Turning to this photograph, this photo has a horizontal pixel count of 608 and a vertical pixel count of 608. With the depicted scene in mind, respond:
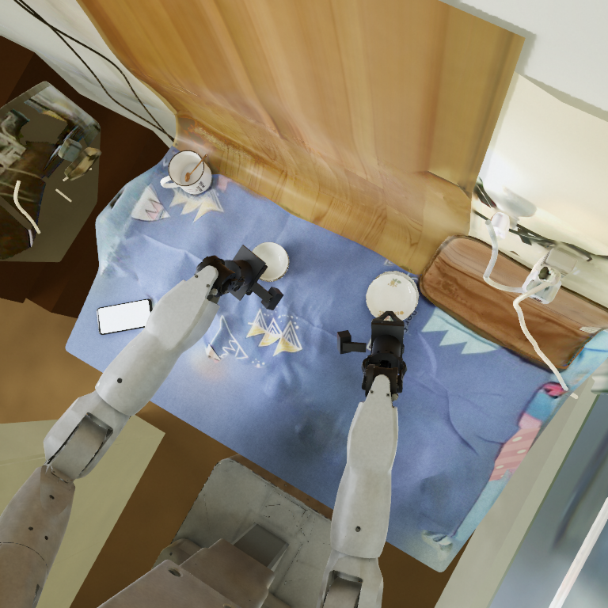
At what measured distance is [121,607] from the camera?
3.304 ft

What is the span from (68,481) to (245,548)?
0.645 m

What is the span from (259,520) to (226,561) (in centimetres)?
47.5

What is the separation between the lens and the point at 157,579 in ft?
3.797

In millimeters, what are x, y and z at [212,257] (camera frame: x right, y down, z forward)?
(-180, -91, 1348)

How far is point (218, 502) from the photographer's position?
2069 mm

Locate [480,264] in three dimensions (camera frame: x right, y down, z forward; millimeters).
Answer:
(357, -81, 1391)

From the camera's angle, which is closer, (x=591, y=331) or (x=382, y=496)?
(x=382, y=496)

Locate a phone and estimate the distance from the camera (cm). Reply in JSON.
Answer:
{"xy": [127, 317], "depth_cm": 164.9}

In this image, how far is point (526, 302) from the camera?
148.9cm

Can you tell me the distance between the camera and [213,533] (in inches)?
81.05

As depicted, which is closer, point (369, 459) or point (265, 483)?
point (369, 459)

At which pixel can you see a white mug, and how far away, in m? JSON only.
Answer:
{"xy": [192, 158], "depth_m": 1.650}

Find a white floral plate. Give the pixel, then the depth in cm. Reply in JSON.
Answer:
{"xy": [377, 297], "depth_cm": 155.9}

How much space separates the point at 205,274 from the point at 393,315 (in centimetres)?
41.5

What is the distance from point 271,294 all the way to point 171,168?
42.4cm

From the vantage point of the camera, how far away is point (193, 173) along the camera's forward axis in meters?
1.674

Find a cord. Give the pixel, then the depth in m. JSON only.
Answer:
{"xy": [528, 336], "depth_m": 1.290}

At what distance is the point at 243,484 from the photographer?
81.31 inches

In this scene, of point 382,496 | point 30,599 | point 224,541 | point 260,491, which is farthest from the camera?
point 260,491

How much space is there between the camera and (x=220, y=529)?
6.751 feet
